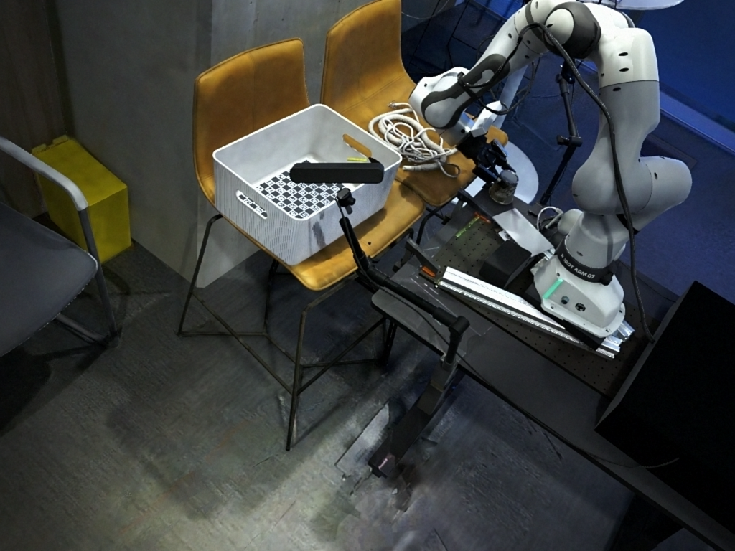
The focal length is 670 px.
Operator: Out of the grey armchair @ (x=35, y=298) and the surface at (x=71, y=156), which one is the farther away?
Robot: The surface at (x=71, y=156).
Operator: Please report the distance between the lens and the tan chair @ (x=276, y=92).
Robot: About 1.75 m.
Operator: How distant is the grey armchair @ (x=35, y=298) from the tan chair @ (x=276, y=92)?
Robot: About 0.80 m.
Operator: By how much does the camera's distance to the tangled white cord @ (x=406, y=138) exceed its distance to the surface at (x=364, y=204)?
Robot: About 0.32 m.
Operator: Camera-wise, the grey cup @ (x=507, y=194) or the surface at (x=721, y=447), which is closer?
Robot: The surface at (x=721, y=447).
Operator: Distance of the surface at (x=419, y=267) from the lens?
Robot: About 1.64 m.
